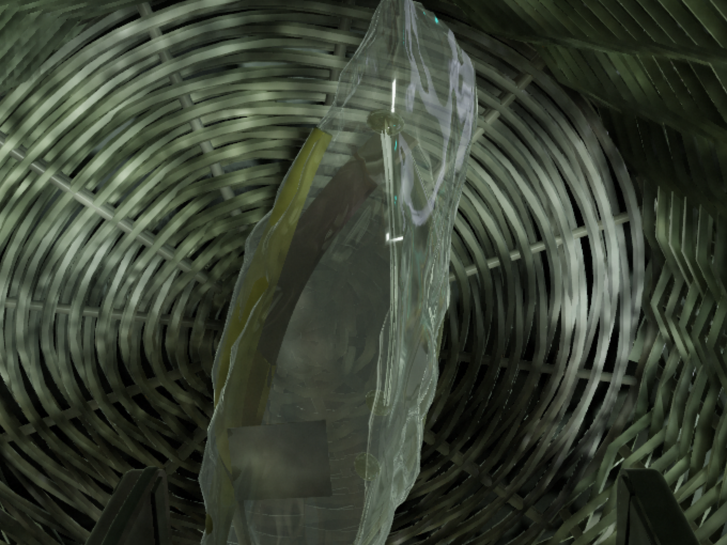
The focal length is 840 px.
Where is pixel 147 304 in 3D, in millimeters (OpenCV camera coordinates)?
(-51, 7, 201)

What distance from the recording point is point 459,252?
8.06 inches

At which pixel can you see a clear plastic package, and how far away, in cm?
(291, 403), 17.4 cm

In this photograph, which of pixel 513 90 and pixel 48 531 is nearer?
pixel 513 90

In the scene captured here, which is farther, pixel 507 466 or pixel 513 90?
pixel 507 466

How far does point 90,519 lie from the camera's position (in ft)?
0.768

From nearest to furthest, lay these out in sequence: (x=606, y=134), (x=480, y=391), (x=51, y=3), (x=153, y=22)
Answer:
(x=51, y=3) < (x=153, y=22) < (x=606, y=134) < (x=480, y=391)

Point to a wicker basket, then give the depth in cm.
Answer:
(711, 90), 12.6 cm

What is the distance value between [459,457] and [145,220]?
102mm

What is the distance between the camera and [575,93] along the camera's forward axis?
0.191 m

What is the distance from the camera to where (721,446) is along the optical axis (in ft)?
0.623

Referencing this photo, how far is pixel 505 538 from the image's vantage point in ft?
0.859

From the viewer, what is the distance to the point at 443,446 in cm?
22.2

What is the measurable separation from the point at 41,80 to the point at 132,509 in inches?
3.75

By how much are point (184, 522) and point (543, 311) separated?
108 millimetres

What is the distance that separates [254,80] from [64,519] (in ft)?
0.399

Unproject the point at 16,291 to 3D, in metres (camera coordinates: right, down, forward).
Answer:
(-0.079, 0.004, 0.196)

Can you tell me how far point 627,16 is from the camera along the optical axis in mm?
112

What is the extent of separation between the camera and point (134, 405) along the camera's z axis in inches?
8.13
